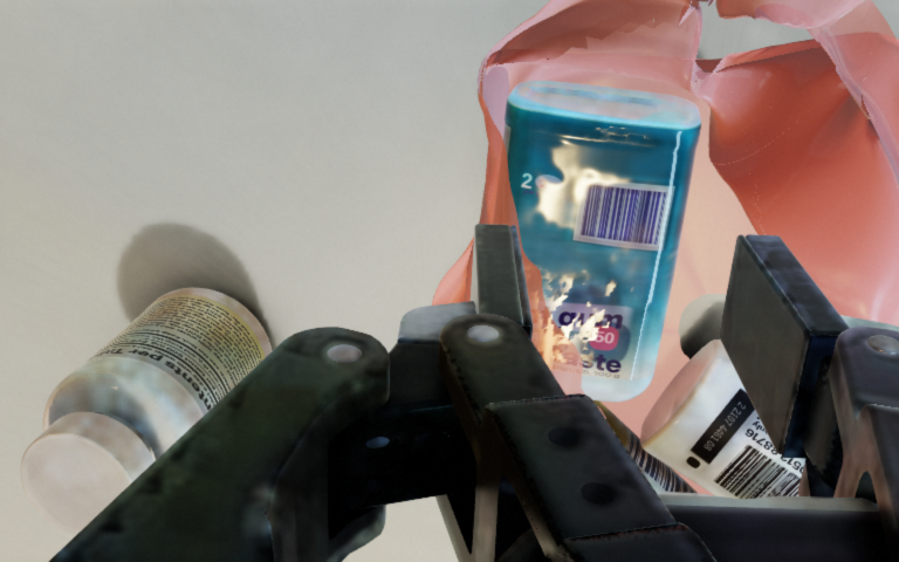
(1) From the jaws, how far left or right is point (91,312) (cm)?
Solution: left 17.4 cm
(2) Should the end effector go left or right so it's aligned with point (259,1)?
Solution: left
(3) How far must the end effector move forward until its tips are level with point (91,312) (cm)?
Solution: around 18.0 cm
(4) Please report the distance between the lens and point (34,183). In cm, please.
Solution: around 36.1 cm
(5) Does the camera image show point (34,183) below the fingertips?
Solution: no
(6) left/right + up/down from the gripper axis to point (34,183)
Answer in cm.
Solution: left 18.9 cm and down 5.1 cm
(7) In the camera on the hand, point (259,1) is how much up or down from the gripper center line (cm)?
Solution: up 1.9 cm
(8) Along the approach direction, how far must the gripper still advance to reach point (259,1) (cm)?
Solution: around 16.9 cm
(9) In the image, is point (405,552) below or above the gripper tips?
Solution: below
